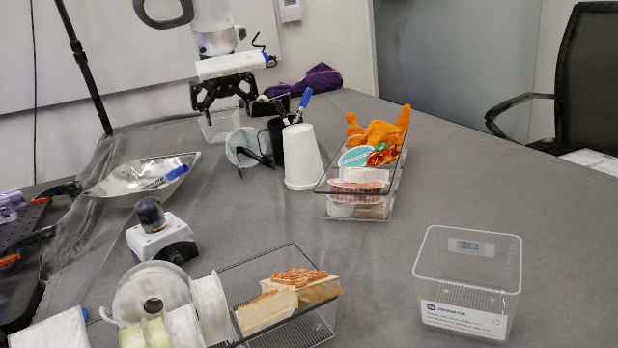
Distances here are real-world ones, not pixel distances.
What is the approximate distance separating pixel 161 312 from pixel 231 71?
48.2cm

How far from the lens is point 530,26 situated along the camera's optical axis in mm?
2097

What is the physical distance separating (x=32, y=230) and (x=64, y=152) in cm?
74.8

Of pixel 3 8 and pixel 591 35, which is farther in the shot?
pixel 591 35

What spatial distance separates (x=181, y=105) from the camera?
4.893 feet

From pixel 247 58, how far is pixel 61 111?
932mm

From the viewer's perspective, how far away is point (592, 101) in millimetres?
1345

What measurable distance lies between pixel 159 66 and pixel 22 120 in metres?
0.482

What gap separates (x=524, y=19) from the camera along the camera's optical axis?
6.951ft

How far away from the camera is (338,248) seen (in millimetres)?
593

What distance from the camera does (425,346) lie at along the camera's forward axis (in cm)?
41.4

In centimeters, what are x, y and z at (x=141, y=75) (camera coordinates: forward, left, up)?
(138.9, 58.9, 34.5)

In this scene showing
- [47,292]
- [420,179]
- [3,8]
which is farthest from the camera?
[3,8]

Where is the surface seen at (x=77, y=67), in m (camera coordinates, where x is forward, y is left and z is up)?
(1.311, 0.768, 0.354)

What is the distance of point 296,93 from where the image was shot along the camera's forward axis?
1517 millimetres

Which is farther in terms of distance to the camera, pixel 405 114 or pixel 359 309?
pixel 405 114

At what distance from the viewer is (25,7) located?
1.209 m
